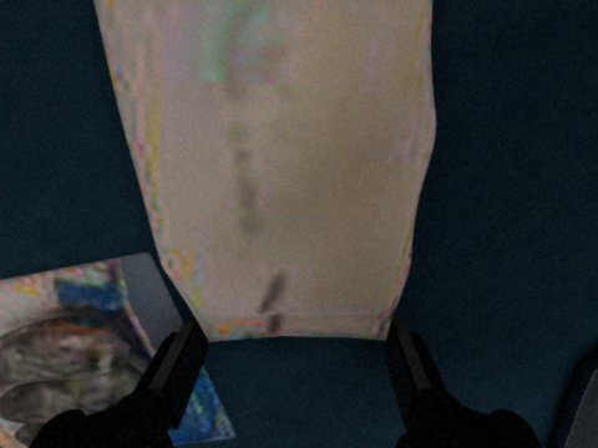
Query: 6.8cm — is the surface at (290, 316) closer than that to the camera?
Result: No
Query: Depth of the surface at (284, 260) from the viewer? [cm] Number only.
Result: 10.4
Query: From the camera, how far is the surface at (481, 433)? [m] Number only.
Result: 0.092
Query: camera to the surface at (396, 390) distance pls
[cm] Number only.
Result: 12.2
